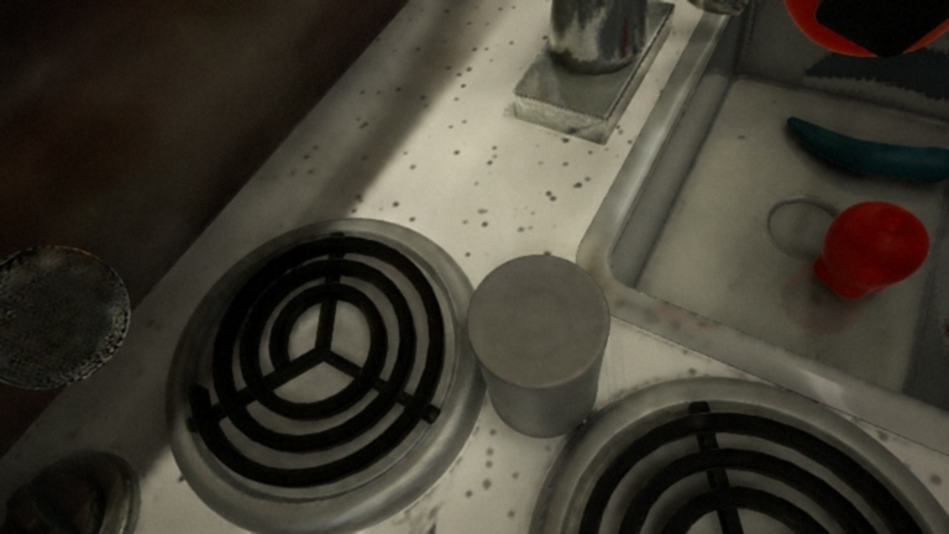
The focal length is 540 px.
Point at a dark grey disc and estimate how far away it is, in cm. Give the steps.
Pixel: (82, 324)
Opposite edges: (65, 246), (65, 385)
Apparent size = 385 - 246 = 139 px
Physical size ≈ 4.2 cm
Distance = focal length × physical size / apparent size = 540 × 4.2 / 139 = 16.3 cm
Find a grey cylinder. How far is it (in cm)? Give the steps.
Pixel: (524, 362)
Opposite edges: (467, 331), (602, 358)
Apparent size = √((602 - 467)² + (358 - 331)²) = 138 px
Physical size ≈ 3.9 cm
Distance = focal length × physical size / apparent size = 540 × 3.9 / 138 = 15.3 cm
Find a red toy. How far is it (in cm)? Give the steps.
Pixel: (847, 262)
Opposite edges: (836, 293), (904, 208)
Apparent size = √((904 - 836)² + (293 - 208)²) = 109 px
Physical size ≈ 4.9 cm
Distance = focal length × physical size / apparent size = 540 × 4.9 / 109 = 24.3 cm
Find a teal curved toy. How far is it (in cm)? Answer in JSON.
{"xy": [847, 156], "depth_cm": 30.4}
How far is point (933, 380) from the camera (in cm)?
24.0
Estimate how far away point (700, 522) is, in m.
0.173
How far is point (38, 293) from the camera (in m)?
0.159
